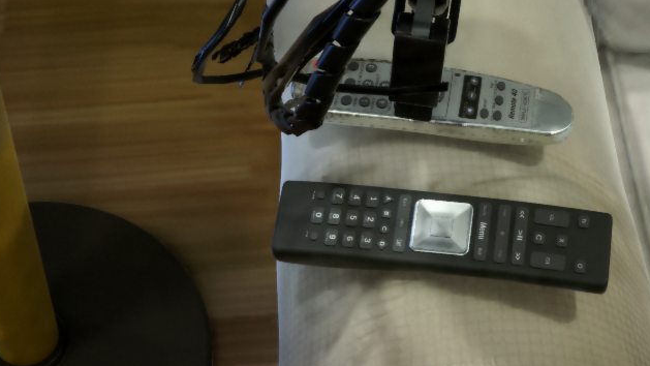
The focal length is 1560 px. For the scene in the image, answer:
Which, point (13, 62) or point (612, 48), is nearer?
point (612, 48)

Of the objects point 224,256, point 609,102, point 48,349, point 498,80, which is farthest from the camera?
point 224,256

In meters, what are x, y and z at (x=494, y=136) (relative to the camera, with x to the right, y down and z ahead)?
(0.099, -0.027, 0.911)

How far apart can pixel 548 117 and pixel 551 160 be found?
40 millimetres

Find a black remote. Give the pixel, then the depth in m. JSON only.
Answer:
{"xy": [539, 232], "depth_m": 0.853}

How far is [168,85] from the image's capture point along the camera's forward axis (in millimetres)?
1778

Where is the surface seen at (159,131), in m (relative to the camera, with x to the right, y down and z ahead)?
(-0.185, -0.057, 1.741)

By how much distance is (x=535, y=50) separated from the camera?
100.7 cm

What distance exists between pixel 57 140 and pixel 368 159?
87.3 cm

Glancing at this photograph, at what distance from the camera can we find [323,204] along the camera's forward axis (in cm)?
87.3

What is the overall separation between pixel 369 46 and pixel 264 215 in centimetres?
72.8

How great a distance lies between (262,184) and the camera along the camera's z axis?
5.593 ft

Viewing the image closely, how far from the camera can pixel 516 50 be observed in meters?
0.992

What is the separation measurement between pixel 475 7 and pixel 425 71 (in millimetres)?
211

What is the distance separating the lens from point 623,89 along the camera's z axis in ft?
3.931

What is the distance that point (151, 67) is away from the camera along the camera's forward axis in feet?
5.879

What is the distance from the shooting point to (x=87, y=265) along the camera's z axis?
159.9cm

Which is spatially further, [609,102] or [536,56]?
[609,102]
